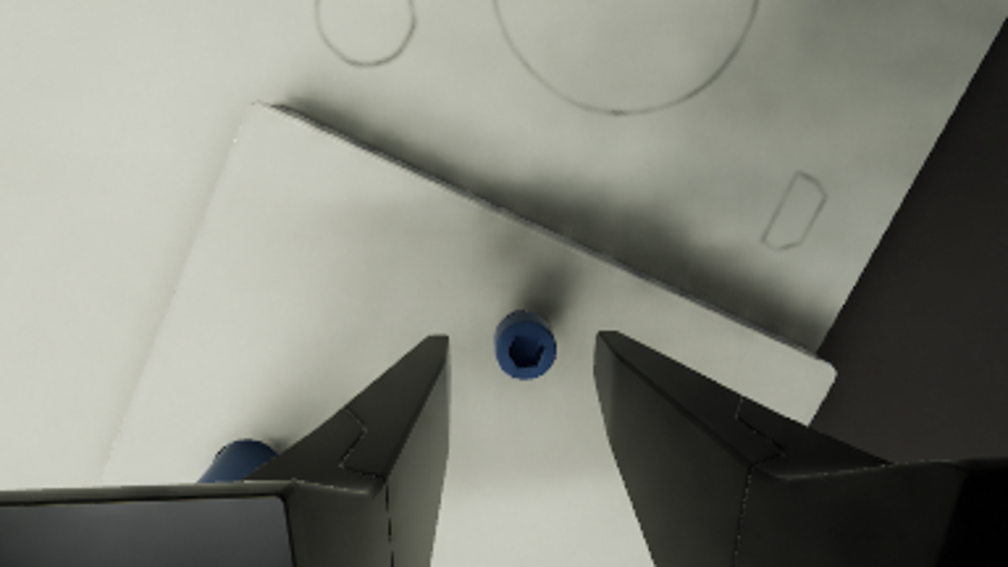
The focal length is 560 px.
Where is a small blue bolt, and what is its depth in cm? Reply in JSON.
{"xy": [523, 347], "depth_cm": 12.0}
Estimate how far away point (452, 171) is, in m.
0.137
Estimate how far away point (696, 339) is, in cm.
13.2
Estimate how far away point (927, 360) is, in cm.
15.7
